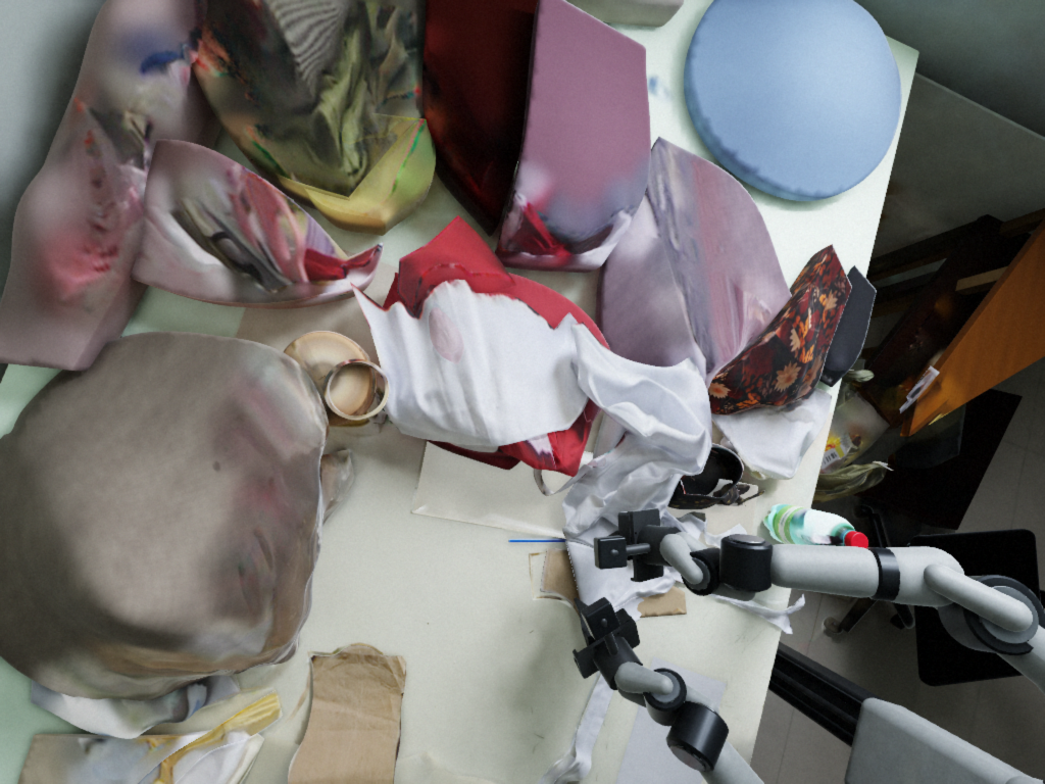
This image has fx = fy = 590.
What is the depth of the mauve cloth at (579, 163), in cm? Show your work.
Actual size ~ 38.4 cm
Edge pixels: (562, 271), (603, 22)
Apparent size = sqrt((603 - 562)**2 + (271 - 22)**2) = 252 px
Depth = focal length * actual size / apparent size = 590 * 38.4 / 252 = 89.9 cm
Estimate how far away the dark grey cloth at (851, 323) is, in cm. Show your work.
Actual size ~ 22.0 cm
Edge pixels: (836, 382), (864, 276)
Apparent size = sqrt((864 - 836)**2 + (382 - 276)**2) = 110 px
Depth = focal length * actual size / apparent size = 590 * 22.0 / 110 = 118.0 cm
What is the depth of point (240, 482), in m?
0.74
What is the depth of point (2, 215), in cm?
80.3
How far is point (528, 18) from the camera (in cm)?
92.6
